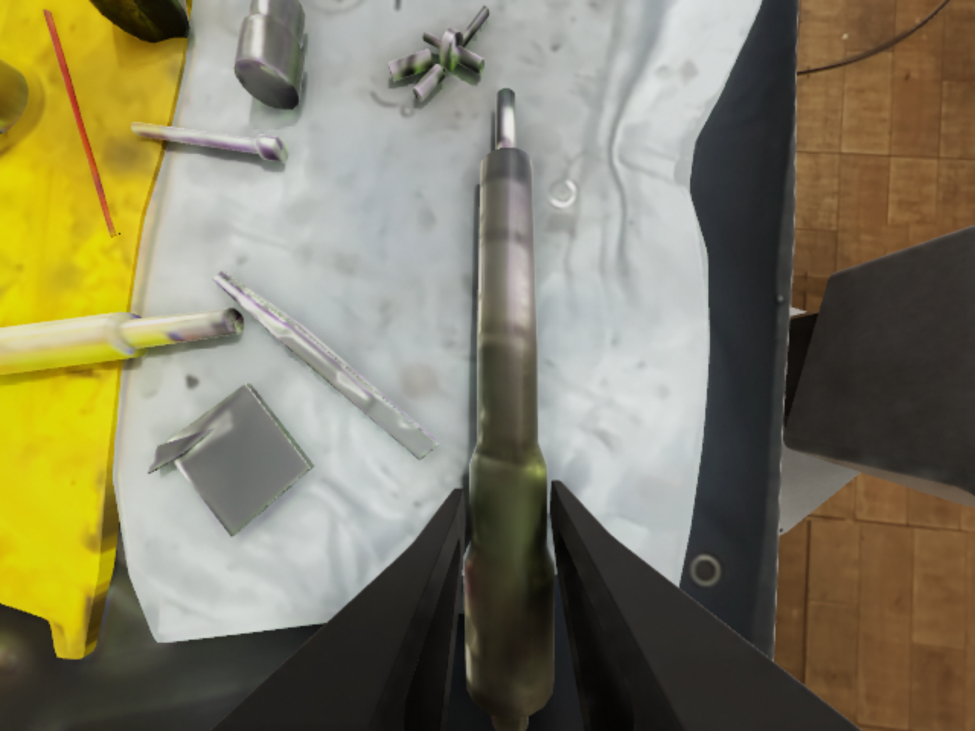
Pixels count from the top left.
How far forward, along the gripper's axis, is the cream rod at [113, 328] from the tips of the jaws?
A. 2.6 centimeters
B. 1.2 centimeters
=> A
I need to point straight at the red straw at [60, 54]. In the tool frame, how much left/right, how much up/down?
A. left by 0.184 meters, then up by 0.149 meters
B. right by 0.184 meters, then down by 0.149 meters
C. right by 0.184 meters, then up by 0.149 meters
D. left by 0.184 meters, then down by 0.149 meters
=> A
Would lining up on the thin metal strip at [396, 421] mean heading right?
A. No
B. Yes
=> A
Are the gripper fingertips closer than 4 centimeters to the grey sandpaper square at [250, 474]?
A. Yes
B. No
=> B
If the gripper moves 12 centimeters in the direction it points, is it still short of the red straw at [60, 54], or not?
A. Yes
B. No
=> B
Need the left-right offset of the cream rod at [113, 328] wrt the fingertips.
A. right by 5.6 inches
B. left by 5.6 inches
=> B
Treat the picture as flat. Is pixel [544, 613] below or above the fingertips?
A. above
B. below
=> B
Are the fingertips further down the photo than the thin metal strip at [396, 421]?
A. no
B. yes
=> B
